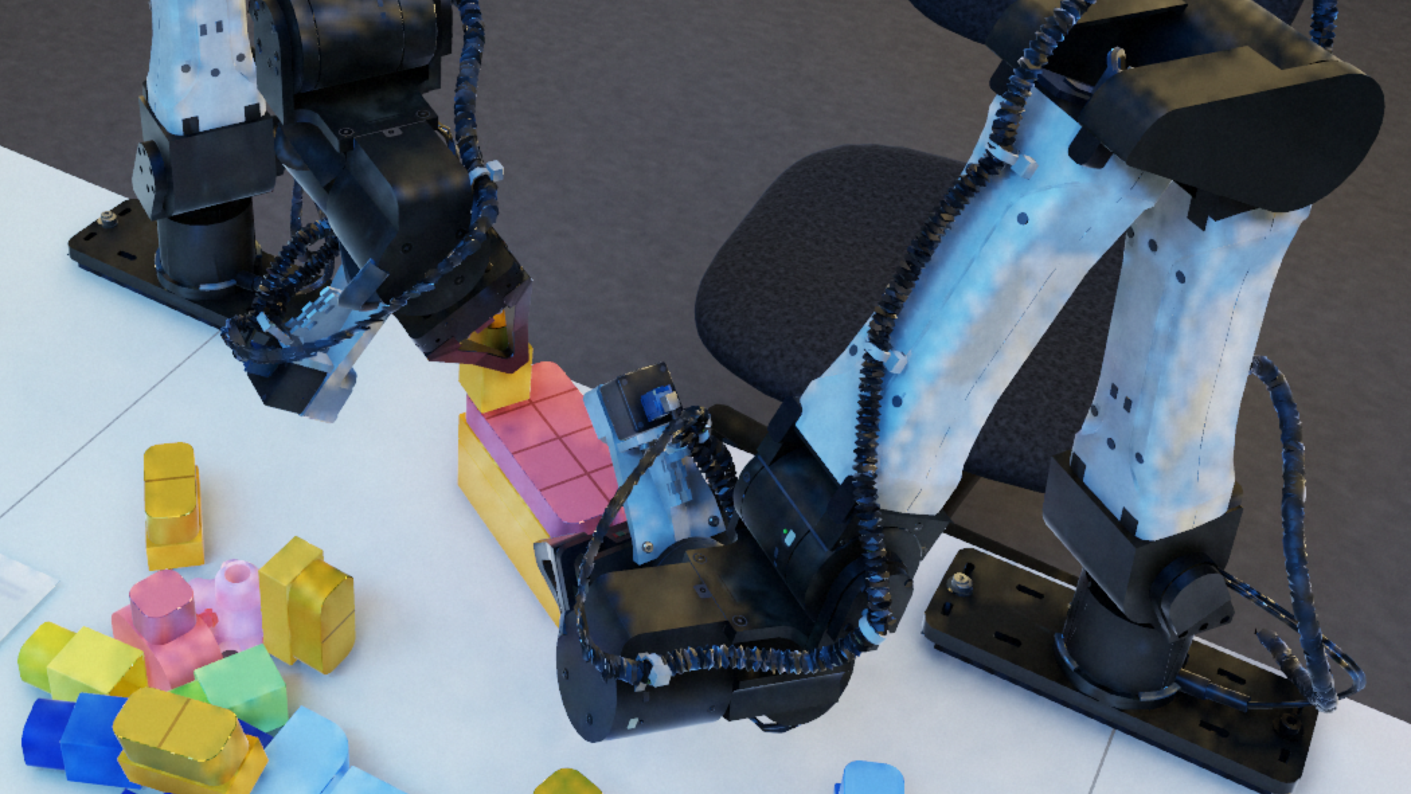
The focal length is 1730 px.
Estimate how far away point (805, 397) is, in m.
0.744
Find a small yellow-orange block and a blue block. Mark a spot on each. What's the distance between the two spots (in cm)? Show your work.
Small yellow-orange block: pixel (171, 530), depth ≈ 95.7 cm
Blue block: pixel (878, 789), depth ≈ 80.5 cm
Gap in the image plane ≈ 37.3 cm
Depth gap = 95.7 − 80.5 = 15.2 cm
Distance = √(gap in the image plane² + depth gap²) = √(37.3² + 15.2²) = 40.3 cm
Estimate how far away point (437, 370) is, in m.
1.121
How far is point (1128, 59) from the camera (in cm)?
71.3
